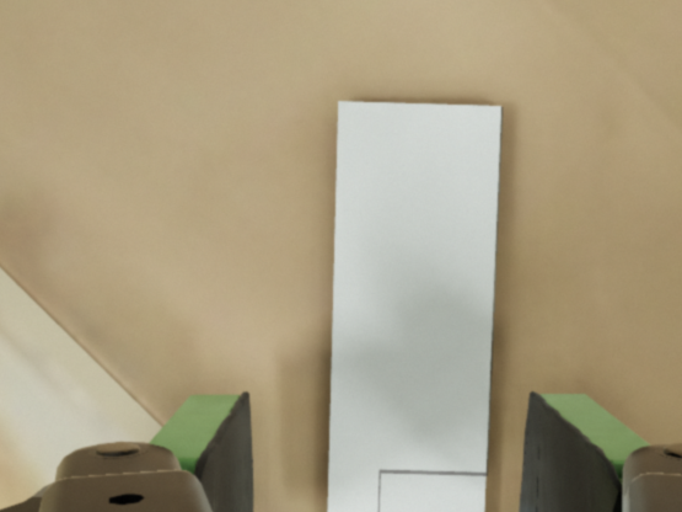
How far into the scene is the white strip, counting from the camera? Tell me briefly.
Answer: Roughly 5.7 inches from the viewpoint.
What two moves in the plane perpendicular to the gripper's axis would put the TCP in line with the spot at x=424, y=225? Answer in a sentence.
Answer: Shift 0.2 inches right and 1.4 inches up.
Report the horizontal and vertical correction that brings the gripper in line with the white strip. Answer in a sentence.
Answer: Correction is 0.3 inches right and 0.5 inches up.
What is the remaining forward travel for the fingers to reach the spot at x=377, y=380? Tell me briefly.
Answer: 0.3 inches ahead.
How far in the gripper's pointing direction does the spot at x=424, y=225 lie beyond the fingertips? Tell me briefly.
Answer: Close to 0.3 inches.
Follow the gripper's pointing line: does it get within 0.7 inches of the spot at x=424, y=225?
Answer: no
